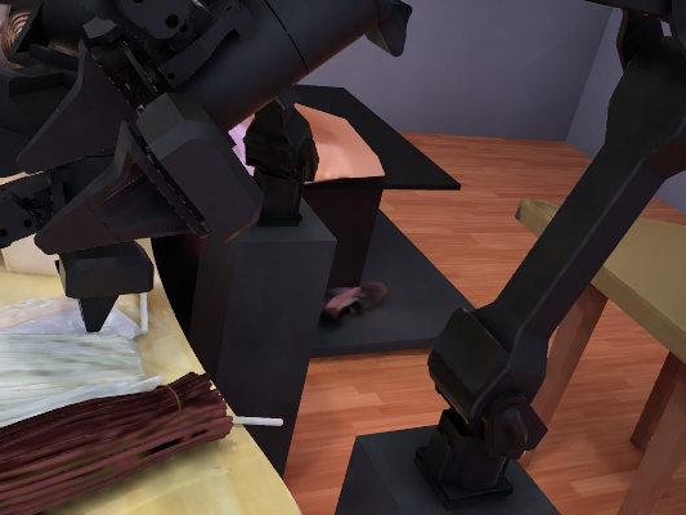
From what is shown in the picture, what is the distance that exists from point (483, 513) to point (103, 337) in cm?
36.0

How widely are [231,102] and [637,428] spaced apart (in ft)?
4.738

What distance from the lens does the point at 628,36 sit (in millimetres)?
556

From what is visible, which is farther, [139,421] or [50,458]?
[139,421]

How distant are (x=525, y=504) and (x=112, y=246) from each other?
16.09 inches

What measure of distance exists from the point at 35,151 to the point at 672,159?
0.416 metres

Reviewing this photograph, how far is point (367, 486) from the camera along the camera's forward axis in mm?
694

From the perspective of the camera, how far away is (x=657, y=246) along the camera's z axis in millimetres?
1325

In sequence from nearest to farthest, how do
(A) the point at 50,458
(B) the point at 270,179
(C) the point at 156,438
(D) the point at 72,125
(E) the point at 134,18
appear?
1. (E) the point at 134,18
2. (D) the point at 72,125
3. (A) the point at 50,458
4. (C) the point at 156,438
5. (B) the point at 270,179

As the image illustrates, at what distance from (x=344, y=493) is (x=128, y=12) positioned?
0.527 meters

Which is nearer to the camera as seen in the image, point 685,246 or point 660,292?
point 660,292

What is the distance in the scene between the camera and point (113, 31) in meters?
0.428

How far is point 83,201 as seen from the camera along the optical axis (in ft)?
1.159

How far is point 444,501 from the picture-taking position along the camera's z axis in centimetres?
65.4

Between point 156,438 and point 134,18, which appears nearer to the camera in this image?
point 134,18

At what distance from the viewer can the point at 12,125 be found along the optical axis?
48.9cm

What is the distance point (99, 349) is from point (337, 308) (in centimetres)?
106.0

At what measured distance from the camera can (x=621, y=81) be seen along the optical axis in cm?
57.1

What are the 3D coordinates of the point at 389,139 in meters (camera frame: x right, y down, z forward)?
(0.095, -0.243, 1.620)

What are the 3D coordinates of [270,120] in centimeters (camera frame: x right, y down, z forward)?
(-8.6, -16.4, 93.3)

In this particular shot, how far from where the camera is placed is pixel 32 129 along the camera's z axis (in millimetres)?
489

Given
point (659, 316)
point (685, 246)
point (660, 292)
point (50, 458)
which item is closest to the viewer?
point (50, 458)

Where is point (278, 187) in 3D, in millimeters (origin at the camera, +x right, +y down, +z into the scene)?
(-84, -92, 1021)
